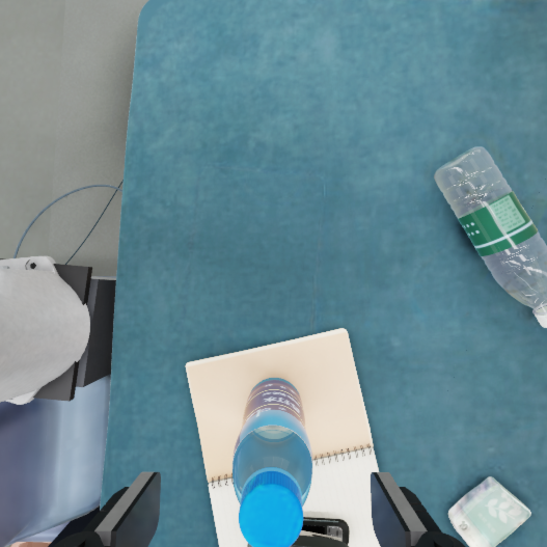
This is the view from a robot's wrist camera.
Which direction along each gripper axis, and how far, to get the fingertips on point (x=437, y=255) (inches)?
right: 8.5 inches / up: 5.4 inches / forward: 11.1 inches
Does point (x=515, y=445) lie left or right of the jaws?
right
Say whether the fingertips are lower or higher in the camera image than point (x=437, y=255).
lower
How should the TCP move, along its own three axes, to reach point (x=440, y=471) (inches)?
right: 8.2 inches / down: 5.3 inches / forward: 11.5 inches
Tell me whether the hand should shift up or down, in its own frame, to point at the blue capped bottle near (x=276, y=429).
down
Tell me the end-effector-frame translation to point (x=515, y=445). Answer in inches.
right: 12.0 inches / down: 4.1 inches / forward: 11.5 inches
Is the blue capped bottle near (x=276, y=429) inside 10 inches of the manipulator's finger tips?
yes
